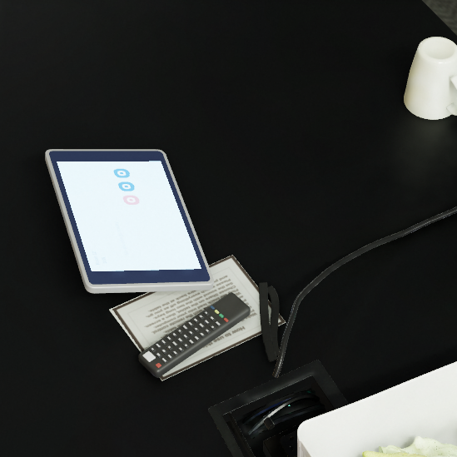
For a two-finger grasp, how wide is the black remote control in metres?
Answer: 0.04
